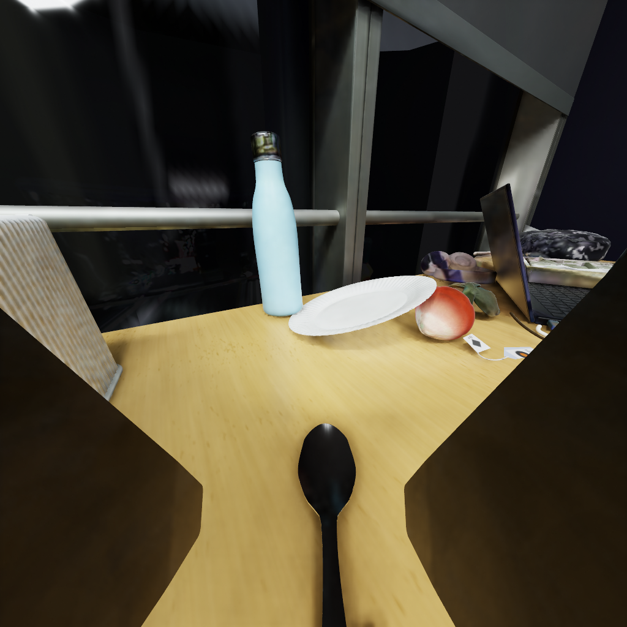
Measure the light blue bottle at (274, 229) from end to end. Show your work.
True size: about 22.6 cm
Endpoints: (267, 160), (283, 316)
Apparent size = sqrt((283 - 267)^2 + (316 - 160)^2) = 157 px
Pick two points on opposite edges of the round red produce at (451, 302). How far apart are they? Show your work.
True size: about 6.8 cm
Endpoints: (442, 286), (468, 331)
Apparent size = sqrt((468 - 442)^2 + (331 - 286)^2) = 52 px
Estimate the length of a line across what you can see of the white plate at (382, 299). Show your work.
True size: about 21.7 cm
Endpoints: (288, 324), (436, 285)
Apparent size = sqrt((436 - 288)^2 + (324 - 285)^2) = 153 px
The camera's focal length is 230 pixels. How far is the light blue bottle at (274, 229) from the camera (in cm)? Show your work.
Depth = focal length * true size / apparent size = 230 * 22.6 / 157 = 33.1 cm
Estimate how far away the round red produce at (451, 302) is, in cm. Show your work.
Depth = focal length * true size / apparent size = 230 * 6.8 / 52 = 30.1 cm
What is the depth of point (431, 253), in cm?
66.7
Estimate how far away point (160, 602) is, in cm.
10.4
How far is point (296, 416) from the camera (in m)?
0.200
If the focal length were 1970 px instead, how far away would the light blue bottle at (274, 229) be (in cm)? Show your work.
Depth = focal length * true size / apparent size = 1970 * 22.6 / 157 = 283.6 cm
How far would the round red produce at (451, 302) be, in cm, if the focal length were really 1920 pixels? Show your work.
Depth = focal length * true size / apparent size = 1920 * 6.8 / 52 = 251.1 cm
